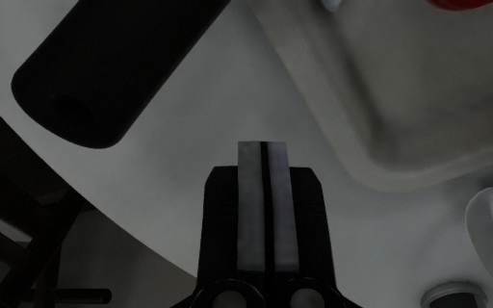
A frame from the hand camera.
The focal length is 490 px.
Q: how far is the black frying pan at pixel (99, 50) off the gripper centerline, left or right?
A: 3.9 cm left, approximately.
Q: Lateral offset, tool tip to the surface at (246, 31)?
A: Maybe 0.3 cm left.
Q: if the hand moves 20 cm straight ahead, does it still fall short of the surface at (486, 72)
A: No.
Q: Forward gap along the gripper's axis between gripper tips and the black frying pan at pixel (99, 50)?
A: 2.0 cm from the fingertips.
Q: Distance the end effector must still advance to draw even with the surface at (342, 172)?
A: 11.2 cm.
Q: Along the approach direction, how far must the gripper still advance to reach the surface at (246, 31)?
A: Something like 11.3 cm.
